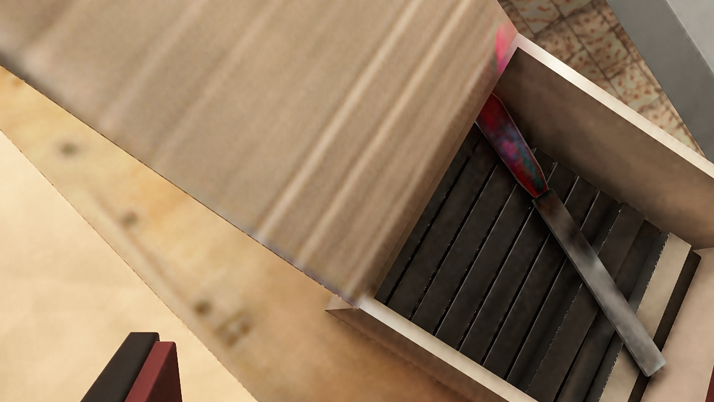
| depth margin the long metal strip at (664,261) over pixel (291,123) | 4.3 inches |
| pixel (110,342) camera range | 8.8 inches |
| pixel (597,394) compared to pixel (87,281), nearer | Pixel (87,281) |
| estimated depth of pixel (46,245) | 8.8 inches |
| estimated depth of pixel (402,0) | 9.3 inches |
